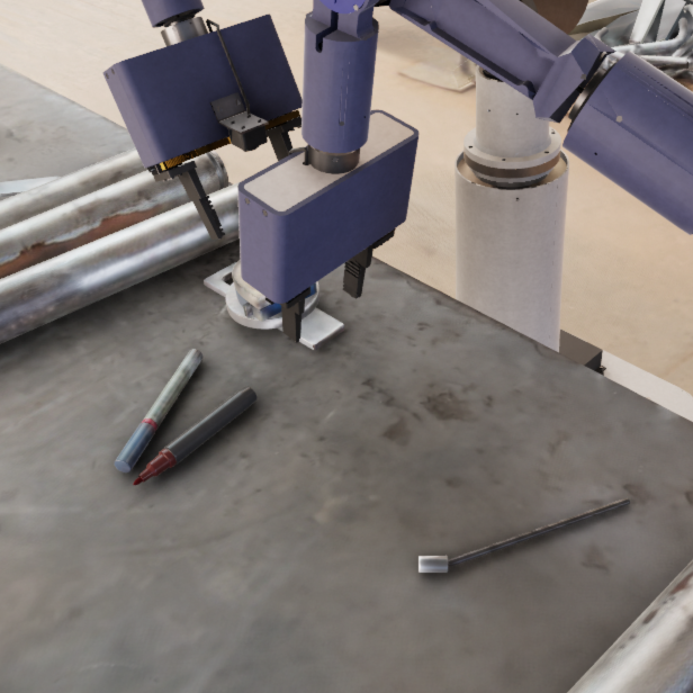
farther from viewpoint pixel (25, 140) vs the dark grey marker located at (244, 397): pixel (25, 140)
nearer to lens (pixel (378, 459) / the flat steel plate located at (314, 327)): pixel (378, 459)
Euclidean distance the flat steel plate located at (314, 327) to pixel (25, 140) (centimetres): 63.4
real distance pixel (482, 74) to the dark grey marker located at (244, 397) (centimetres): 62.5
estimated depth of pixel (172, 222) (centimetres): 83.0
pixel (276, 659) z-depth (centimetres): 51.1
